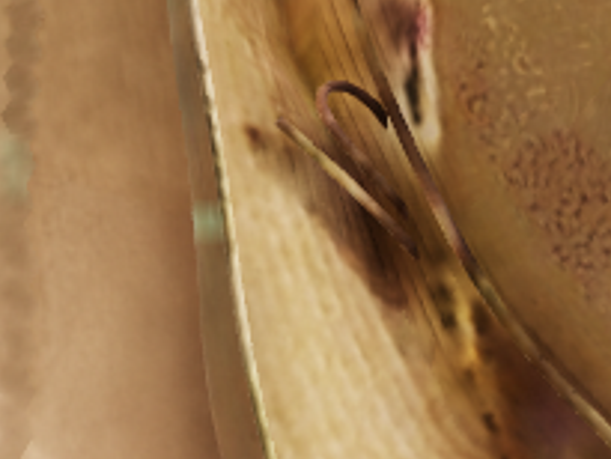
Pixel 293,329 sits 24 cm from the camera.
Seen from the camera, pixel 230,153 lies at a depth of 24 cm.
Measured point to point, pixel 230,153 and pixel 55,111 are 4 cm apart.
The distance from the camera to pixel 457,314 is 25 cm.
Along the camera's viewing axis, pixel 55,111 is 26 cm out.
